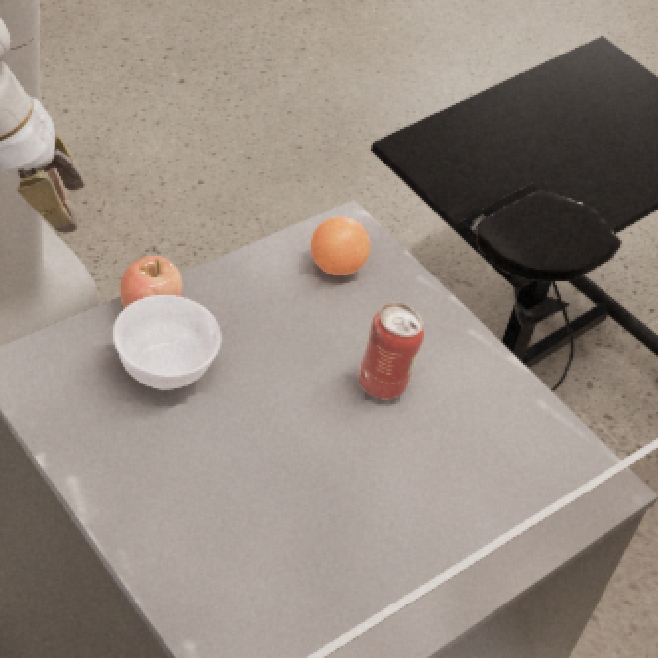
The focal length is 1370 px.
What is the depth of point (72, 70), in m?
3.529
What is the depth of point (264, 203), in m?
3.252
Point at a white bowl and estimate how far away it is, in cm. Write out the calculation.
Position in the image: (149, 328)
Edge pixels: (120, 356), (217, 324)
Apparent size = √((217 − 120)² + (356 − 324)²) = 102 px
Actual size ≈ 12.9 cm
Distance = focal length × actual size / apparent size = 1370 × 12.9 / 102 = 173.3 cm
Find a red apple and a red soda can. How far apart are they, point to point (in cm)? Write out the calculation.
Red apple: pixel (167, 274), depth ≈ 170.6 cm
Red soda can: pixel (391, 328), depth ≈ 161.8 cm
Offset in the image plane ≈ 27.7 cm
Depth offset = 170.6 − 161.8 = 8.8 cm
Total distance = √(offset in the image plane² + depth offset²) = √(27.7² + 8.8²) = 29.1 cm
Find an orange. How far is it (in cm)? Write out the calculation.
Position in the image: (347, 248)
Edge pixels: (319, 225), (360, 266)
Apparent size = √((360 − 319)² + (266 − 225)²) = 58 px
Actual size ≈ 7.7 cm
Distance = focal length × actual size / apparent size = 1370 × 7.7 / 58 = 181.9 cm
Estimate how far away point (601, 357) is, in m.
3.015
